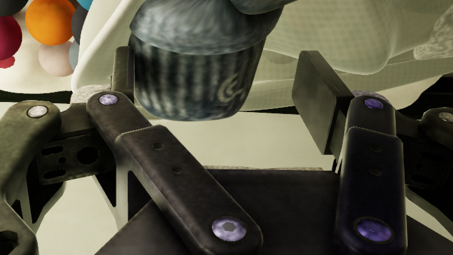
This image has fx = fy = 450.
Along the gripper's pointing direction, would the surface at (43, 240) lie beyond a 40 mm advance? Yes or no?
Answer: yes
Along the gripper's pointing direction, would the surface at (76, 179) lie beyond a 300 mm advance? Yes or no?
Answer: no
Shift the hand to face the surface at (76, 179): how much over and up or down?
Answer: 84 mm to the left; 150 mm down
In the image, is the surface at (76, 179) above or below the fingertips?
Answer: below
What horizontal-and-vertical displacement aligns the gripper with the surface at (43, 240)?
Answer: 105 mm to the left; 175 mm down
